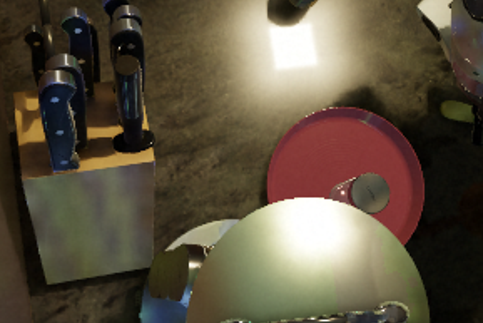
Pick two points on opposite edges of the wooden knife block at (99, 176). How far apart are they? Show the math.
True size ≈ 11.0 cm
Endpoints: (23, 189), (155, 167)
Apparent size = √((155 - 23)² + (189 - 167)²) = 134 px
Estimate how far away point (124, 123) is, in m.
0.675
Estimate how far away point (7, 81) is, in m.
0.912
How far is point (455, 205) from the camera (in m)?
0.999
